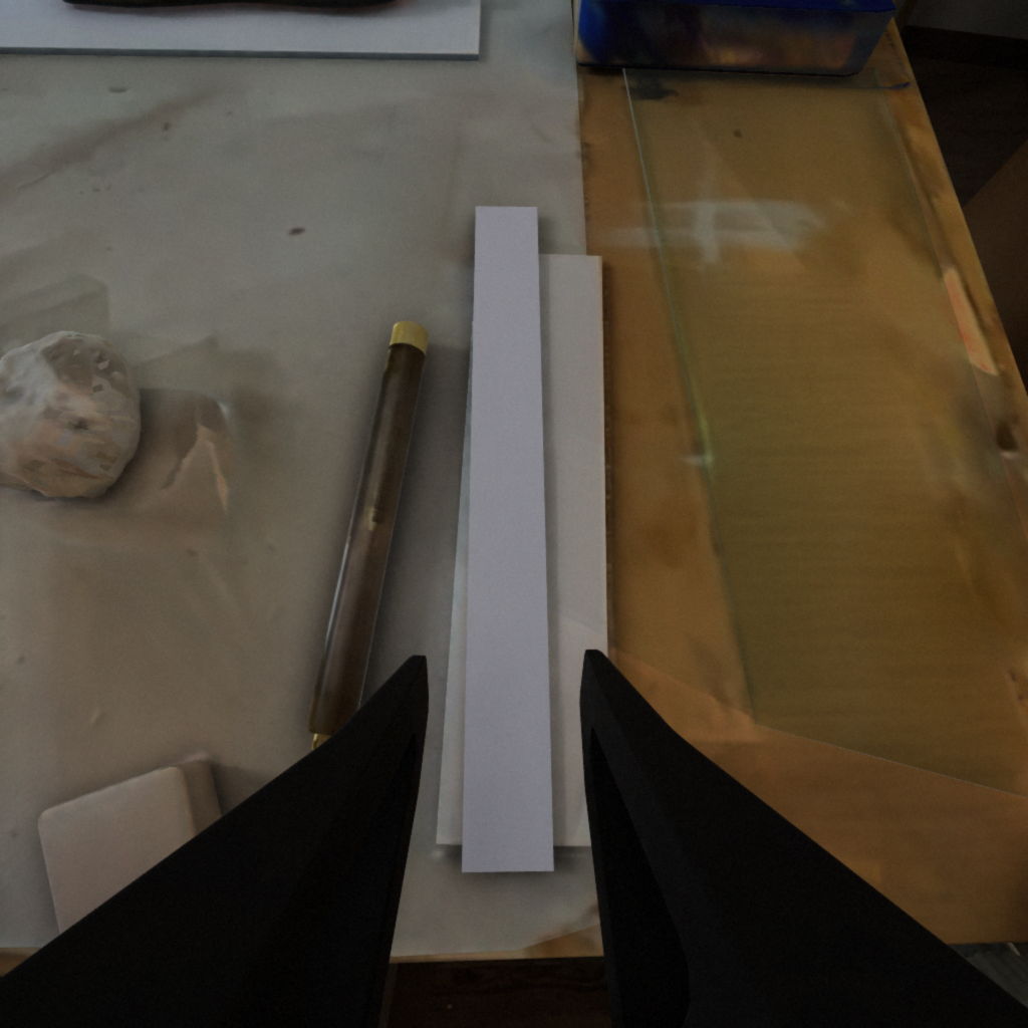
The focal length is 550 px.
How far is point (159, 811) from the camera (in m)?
0.135
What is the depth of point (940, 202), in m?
0.223
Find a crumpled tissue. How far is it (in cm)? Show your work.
Pixel: (43, 391)
Opposite edges: (70, 331), (70, 496)
Size in pixels = 496 − 331 = 165 px
True size ≈ 4.8 cm
Depth = focal length × true size ÷ size in pixels = 550 × 4.8 ÷ 165 = 16.0 cm
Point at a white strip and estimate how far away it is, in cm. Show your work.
Pixel: (502, 443)
Opposite edges: (507, 206), (507, 871)
Size in pixels = 871 − 206 = 665 px
True size ≈ 21.9 cm
Depth = focal length × true size ÷ size in pixels = 550 × 21.9 ÷ 665 = 18.1 cm
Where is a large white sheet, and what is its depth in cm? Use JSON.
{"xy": [391, 40], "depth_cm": 24.2}
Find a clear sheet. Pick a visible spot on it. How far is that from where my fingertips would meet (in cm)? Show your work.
Where the fingertips would meet: pixel (504, 677), depth ≈ 11.2 cm
Clear sheet: pixel (822, 366), depth ≈ 19.4 cm
Forward = object depth − fingertip depth = 19.4 − 11.2 = 8.2 cm
Right of the fingertips ≈ 11.1 cm
Down from the fingertips ≈ -8.5 cm
Straight-line distance = √(forward² + right² + down²) = √(8.2² + 11.1² + (-8.5)²) = 16.2 cm
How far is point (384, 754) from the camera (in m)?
0.078
